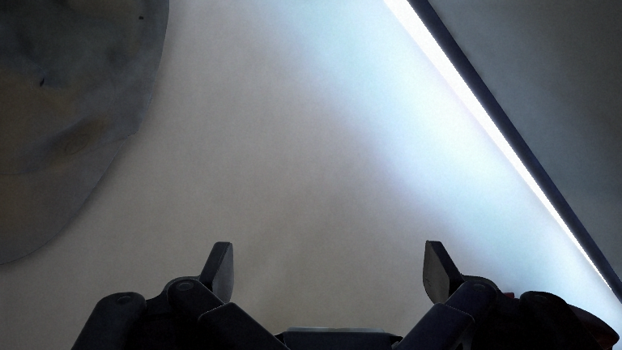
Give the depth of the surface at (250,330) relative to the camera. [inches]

Roughly 4.7 inches.

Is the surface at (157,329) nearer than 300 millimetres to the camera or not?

yes

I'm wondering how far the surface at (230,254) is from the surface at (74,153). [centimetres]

Best guess: 14.8 centimetres.

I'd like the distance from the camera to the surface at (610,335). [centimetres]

That's 47.0 centimetres.

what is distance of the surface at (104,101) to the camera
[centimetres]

Around 25.1 centimetres.

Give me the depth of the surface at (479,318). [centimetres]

That's 13.3 centimetres.

